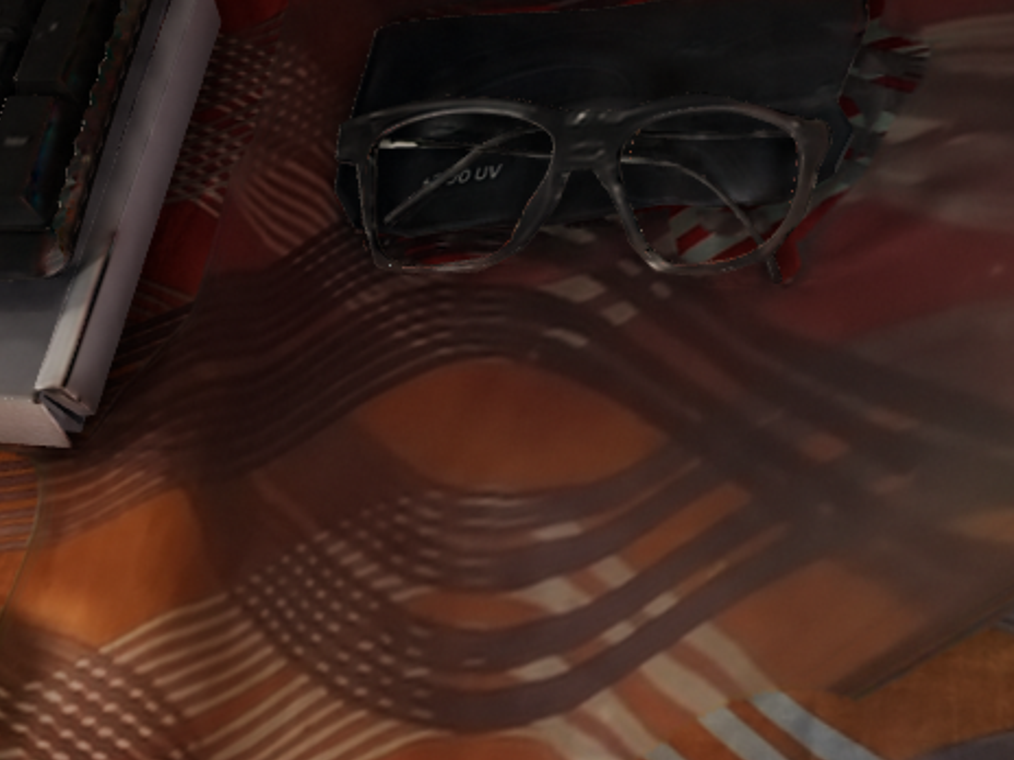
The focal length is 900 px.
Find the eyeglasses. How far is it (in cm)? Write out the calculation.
Location: (466, 199)
Opposite edges: (358, 180), (812, 189)
Span in the image = sqrt((812 - 358)^2 + (189 - 180)^2) = 454 px
Actual span: about 13.4 cm
Depth = focal length * actual span / span in the image = 900 * 13.4 / 454 = 26.6 cm
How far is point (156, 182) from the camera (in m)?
0.291
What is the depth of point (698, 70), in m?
0.284
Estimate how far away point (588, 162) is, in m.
0.260
